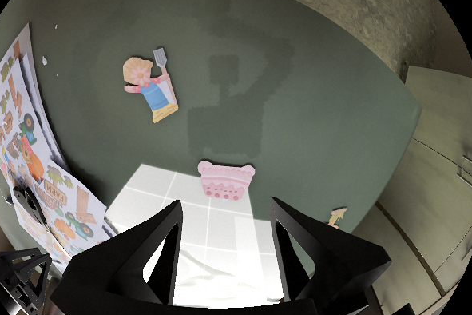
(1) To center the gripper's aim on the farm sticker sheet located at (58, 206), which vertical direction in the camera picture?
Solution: To point right at the farm sticker sheet located at (58, 206), the image-frame shift for the gripper is down.
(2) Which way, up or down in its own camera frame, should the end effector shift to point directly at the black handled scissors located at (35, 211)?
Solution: For the jaws to point directly at the black handled scissors located at (35, 211), the camera frame direction is down.
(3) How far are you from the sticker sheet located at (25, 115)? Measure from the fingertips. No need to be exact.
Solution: The distance from the fingertips to the sticker sheet located at (25, 115) is 24 cm.
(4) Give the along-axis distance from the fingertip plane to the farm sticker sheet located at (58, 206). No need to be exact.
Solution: Measured along the approach axis, the fingertips are short of the farm sticker sheet located at (58, 206) by 3 cm.
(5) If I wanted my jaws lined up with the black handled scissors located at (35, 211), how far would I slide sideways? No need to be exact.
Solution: The left-right offset of the black handled scissors located at (35, 211) with respect to the end effector is 28 cm left.
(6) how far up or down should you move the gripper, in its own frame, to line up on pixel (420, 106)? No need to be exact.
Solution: To line the gripper up with pixel (420, 106) in its own frame, it must move 8 cm up.
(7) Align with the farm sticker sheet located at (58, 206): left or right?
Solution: The farm sticker sheet located at (58, 206) lies to the gripper's left.
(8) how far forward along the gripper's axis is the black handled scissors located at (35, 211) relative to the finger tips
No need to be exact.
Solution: The black handled scissors located at (35, 211) lie ahead of the gripper tips, along the gripper axis, by 3 cm.
